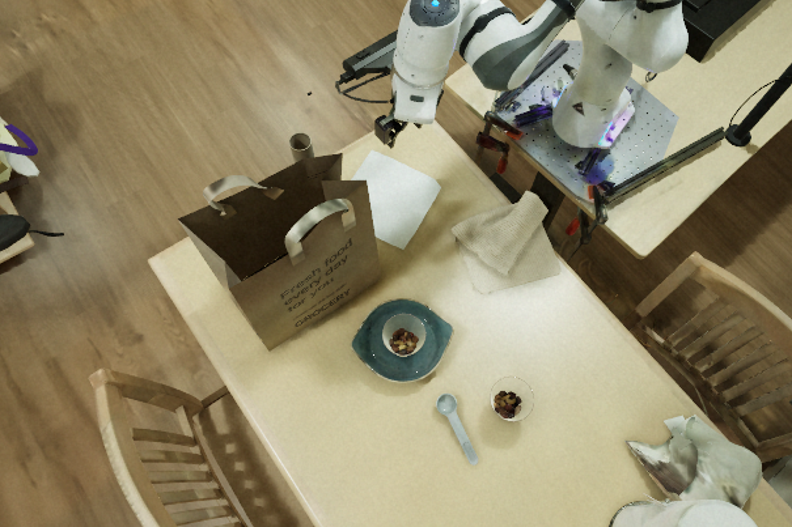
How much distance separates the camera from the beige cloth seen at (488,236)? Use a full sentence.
In this image, the depth of the beige cloth seen at (488,236) is roughly 1.40 m.
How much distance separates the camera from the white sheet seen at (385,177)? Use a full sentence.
In this image, the depth of the white sheet seen at (385,177) is roughly 1.47 m.
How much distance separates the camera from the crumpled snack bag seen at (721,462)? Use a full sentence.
In this image, the depth of the crumpled snack bag seen at (721,462) is roughly 1.13 m.
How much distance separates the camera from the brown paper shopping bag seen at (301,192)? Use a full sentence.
In this image, the depth of the brown paper shopping bag seen at (301,192) is roughly 1.17 m.
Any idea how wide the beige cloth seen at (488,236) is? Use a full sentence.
The width across the beige cloth seen at (488,236) works out to 0.21 m.
